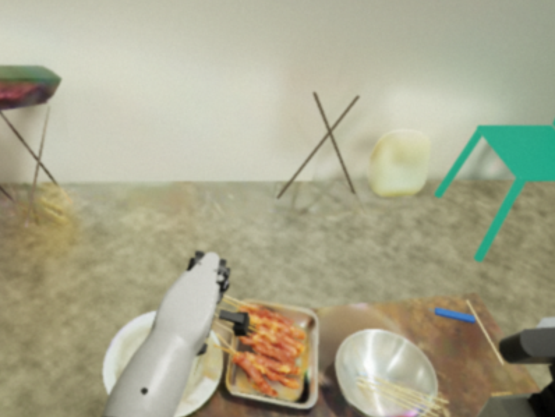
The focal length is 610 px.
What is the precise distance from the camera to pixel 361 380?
1539 millimetres

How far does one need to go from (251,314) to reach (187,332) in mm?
622

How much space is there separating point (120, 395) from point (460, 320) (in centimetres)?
113.2

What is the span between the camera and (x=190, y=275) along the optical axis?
1057mm

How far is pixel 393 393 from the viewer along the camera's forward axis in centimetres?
154.8

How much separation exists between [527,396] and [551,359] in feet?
0.25

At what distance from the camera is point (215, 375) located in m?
1.47

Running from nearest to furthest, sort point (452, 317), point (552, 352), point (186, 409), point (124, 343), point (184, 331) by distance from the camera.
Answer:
point (552, 352) < point (184, 331) < point (186, 409) < point (124, 343) < point (452, 317)

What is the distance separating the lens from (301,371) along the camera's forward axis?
5.080 feet

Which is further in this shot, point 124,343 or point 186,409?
point 124,343

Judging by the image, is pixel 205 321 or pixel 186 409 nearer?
pixel 205 321

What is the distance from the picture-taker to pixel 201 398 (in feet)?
4.67

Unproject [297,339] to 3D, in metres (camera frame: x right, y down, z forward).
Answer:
(0.047, 0.349, 1.619)

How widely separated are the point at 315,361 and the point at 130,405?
0.71m

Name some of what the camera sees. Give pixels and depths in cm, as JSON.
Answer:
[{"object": "metal tray", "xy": [308, 361], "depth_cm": 155.9}]

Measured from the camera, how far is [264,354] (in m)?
1.54

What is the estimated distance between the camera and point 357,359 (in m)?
1.57

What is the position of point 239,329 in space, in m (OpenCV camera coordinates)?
(-0.078, 0.240, 1.187)
